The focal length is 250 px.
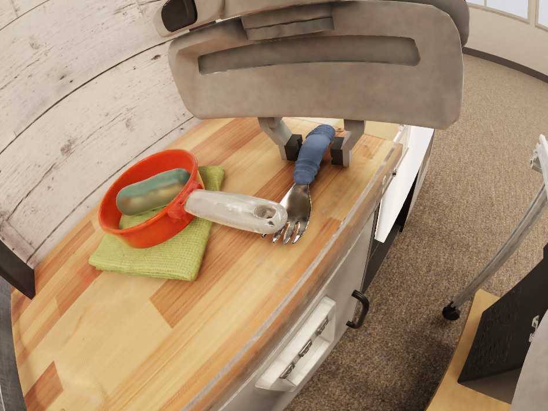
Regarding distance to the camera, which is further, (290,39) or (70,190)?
(70,190)

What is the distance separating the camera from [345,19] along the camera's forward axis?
0.097 metres

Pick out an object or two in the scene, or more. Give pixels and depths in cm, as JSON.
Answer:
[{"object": "fork", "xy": [301, 212], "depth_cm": 16.0}, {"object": "green cloth", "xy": [110, 255], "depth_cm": 15.5}, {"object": "red pot", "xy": [155, 226], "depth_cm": 14.2}]

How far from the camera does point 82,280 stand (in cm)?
15.9

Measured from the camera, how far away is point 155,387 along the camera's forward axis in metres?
0.097

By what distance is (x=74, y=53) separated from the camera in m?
0.151

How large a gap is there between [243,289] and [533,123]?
81.30 inches

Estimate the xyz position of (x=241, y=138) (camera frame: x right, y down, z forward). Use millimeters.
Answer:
(-34, -70, 250)

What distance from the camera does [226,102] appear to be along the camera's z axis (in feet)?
0.547

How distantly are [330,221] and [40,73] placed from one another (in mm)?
289

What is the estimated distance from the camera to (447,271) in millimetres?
584

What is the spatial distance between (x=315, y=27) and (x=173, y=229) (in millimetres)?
147

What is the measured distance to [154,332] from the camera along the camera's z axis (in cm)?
12.1

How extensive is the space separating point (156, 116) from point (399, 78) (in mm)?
257

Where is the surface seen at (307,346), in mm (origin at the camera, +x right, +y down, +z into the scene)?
(31, 128, 198)

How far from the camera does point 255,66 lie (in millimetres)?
139

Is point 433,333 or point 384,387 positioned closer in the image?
point 384,387

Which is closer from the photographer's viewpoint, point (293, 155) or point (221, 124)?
point (293, 155)
